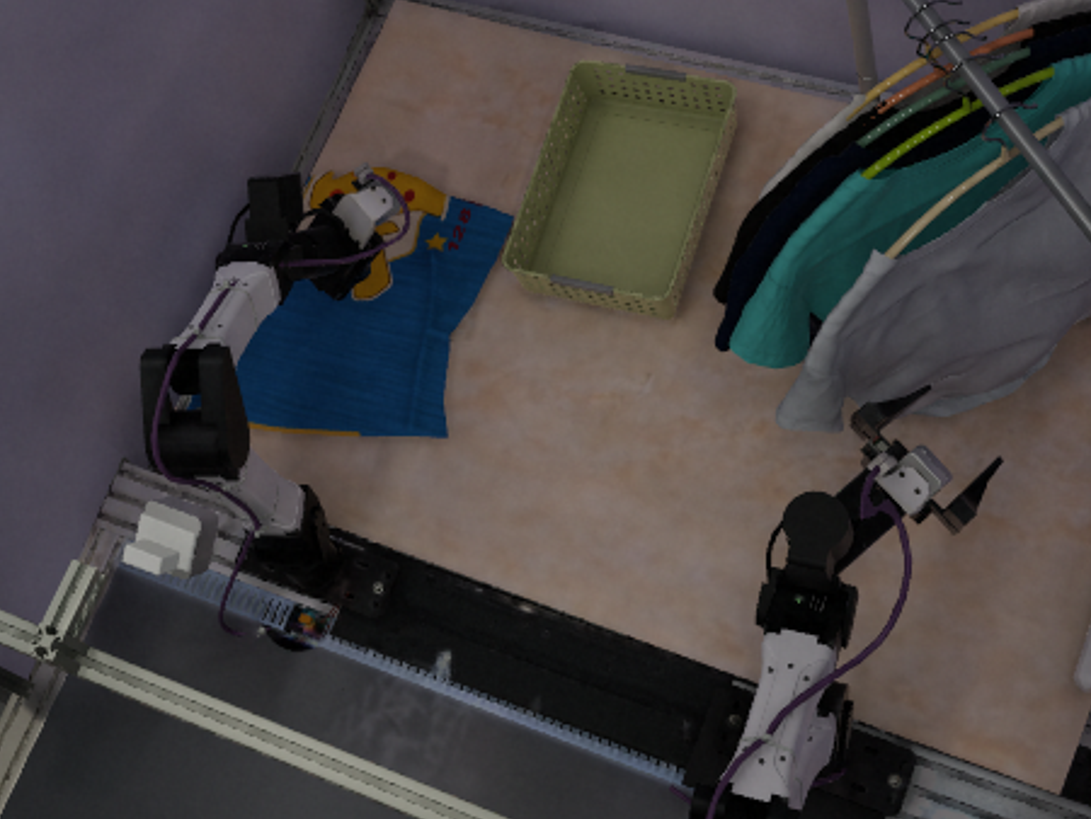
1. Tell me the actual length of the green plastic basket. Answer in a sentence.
The physical length of the green plastic basket comes to roughly 31cm.
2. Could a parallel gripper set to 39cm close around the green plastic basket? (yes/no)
Yes
